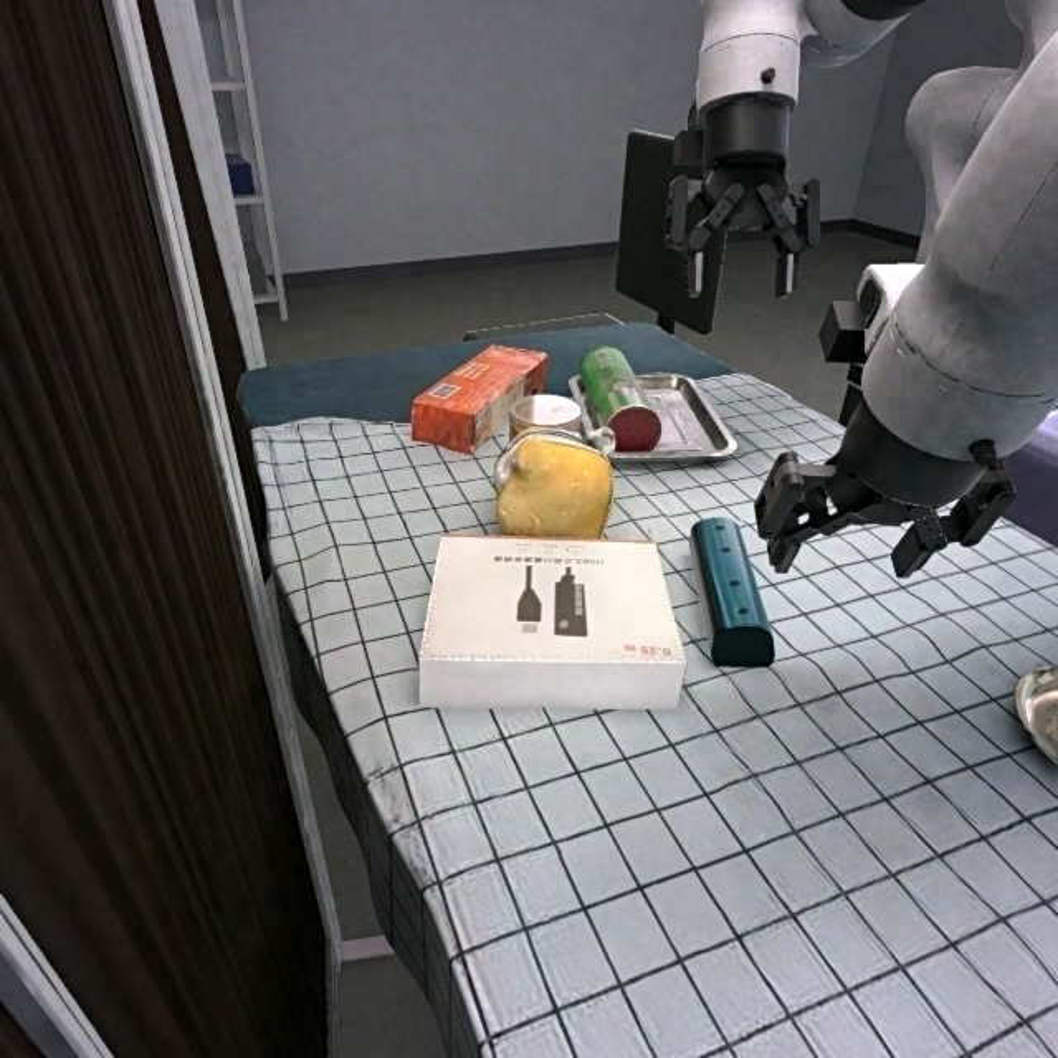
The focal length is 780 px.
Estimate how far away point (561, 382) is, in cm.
114.1
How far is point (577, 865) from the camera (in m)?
0.481
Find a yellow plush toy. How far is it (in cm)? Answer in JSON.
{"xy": [566, 463], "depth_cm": 70.3}
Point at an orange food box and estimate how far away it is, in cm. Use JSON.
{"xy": [516, 372], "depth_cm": 101.2}
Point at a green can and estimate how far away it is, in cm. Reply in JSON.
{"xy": [600, 371], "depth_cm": 100.7}
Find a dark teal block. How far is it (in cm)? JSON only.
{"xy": [726, 595], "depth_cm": 64.3}
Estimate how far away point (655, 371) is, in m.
1.187
